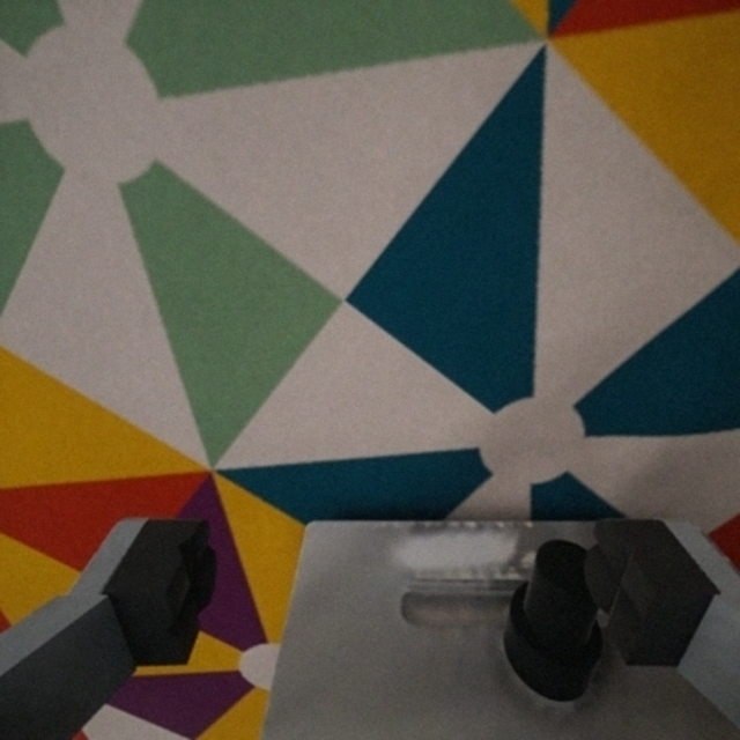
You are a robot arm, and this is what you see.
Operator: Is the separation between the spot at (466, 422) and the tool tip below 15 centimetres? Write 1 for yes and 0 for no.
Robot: 1
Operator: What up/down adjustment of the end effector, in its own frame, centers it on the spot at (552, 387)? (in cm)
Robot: It's 1.2 centimetres down.
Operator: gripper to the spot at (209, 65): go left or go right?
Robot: Left, judging by the image.
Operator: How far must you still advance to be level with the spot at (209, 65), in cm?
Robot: 9.1 centimetres more.
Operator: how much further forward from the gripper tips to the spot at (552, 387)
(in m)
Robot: Still 0.085 metres.
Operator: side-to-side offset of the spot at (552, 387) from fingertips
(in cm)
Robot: For the spot at (552, 387): 6.3 centimetres right.
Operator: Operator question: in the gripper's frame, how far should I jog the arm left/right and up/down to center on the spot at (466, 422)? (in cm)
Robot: Go 3.2 centimetres right and 2.8 centimetres down.
